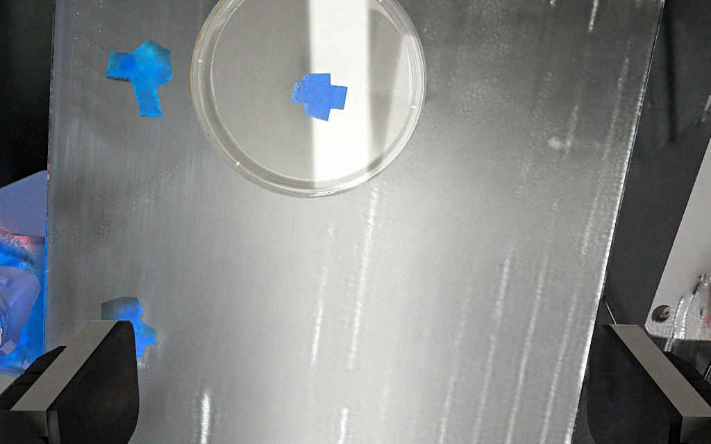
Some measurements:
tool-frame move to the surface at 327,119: 1.4 cm left, then 2.4 cm up, then 17.3 cm forward
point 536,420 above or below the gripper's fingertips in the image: below
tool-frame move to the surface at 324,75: 1.5 cm left, then 4.1 cm up, then 17.4 cm forward
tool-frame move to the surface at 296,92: 2.7 cm left, then 3.5 cm up, then 17.4 cm forward
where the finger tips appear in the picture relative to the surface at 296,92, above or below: below
